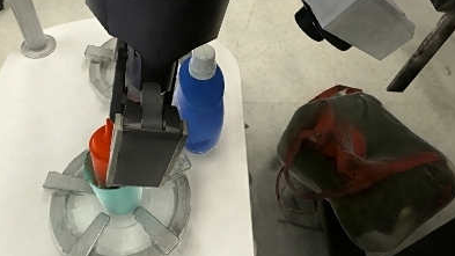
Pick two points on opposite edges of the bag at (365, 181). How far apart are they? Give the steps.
Real span ≈ 29.8 cm
Opposite edges: (290, 119), (419, 226)
Span in the image = √((419 − 290)² + (226 − 119)²) = 168 px
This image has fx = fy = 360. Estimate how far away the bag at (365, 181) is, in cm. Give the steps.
Depth = focal length × real span ÷ span in the image = 360 × 29.8 ÷ 168 = 63.9 cm
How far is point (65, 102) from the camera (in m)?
0.427
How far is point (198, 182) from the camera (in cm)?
37.1
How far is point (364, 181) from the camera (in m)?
0.609
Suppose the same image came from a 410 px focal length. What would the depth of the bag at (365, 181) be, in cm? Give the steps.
Depth = focal length × real span ÷ span in the image = 410 × 29.8 ÷ 168 = 72.7 cm
